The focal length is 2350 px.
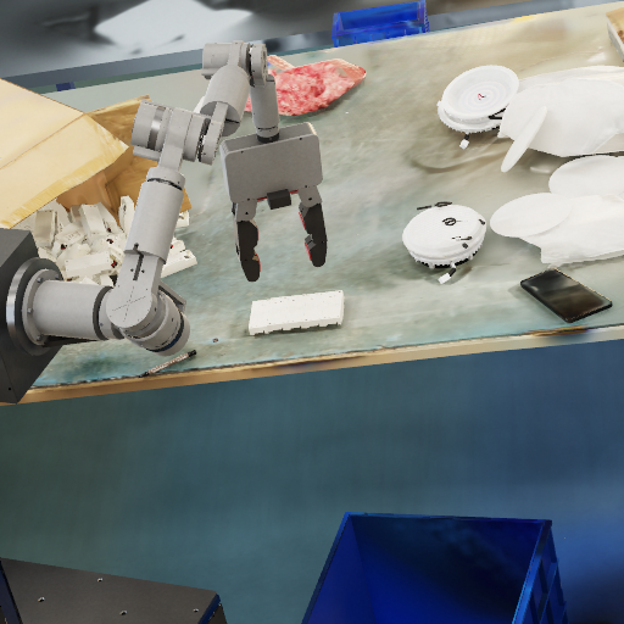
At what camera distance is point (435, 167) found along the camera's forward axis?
500.8 centimetres

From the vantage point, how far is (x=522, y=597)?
4.457 m

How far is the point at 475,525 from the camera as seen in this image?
4.667 metres

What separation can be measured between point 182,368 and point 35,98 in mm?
756

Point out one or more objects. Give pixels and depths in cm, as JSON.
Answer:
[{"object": "black phone", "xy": [573, 307], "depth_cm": 448.3}]

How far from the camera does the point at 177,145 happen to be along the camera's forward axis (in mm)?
3911

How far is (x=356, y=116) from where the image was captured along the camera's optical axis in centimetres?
524.8

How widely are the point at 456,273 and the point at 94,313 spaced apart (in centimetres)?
99.6

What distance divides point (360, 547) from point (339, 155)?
889 millimetres

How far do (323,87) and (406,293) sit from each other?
817mm

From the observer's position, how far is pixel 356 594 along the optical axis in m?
4.789

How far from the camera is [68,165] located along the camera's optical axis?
15.560 feet

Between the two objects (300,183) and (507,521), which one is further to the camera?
(507,521)

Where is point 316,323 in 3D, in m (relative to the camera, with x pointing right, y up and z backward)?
(0.008, -0.023, -4.598)

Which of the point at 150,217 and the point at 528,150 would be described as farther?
the point at 528,150

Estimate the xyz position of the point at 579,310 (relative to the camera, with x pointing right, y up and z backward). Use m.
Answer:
(0.510, 0.003, -4.473)

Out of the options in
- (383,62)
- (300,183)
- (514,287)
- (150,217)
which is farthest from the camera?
(383,62)

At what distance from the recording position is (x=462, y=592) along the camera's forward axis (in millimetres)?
4791
